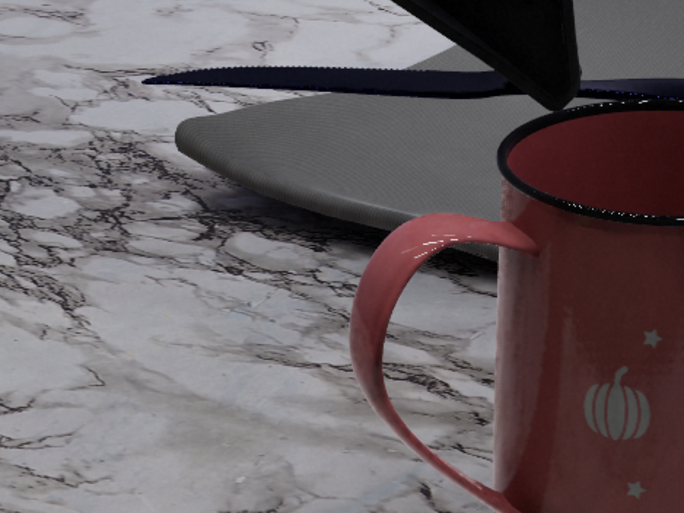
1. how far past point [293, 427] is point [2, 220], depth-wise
158 mm
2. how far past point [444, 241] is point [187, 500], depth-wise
121 mm
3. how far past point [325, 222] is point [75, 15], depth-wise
223 mm
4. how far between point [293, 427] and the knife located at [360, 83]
120 mm
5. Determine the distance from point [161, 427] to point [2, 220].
181 mm
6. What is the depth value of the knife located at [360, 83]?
968 mm
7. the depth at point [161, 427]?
913 mm
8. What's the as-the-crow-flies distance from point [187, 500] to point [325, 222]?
218 mm
